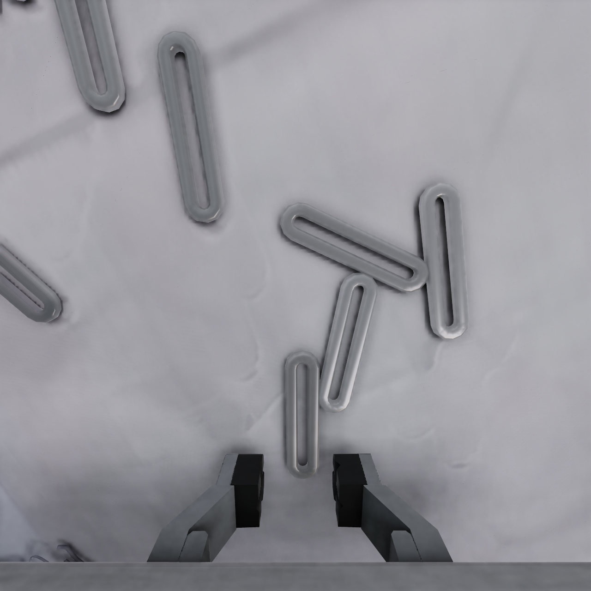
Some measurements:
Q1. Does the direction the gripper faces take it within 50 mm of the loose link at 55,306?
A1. No

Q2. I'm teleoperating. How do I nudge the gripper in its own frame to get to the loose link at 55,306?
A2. 9 cm to the left; 7 cm up; 1 cm forward

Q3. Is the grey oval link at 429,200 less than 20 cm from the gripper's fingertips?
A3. Yes

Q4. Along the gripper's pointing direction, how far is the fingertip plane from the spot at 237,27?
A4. 1 cm

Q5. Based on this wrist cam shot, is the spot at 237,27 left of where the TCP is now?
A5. Yes

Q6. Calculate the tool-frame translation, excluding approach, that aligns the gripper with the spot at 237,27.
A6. 2 cm to the left; 16 cm up

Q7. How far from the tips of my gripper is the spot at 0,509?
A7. 14 cm

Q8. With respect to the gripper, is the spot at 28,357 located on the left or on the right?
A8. Left

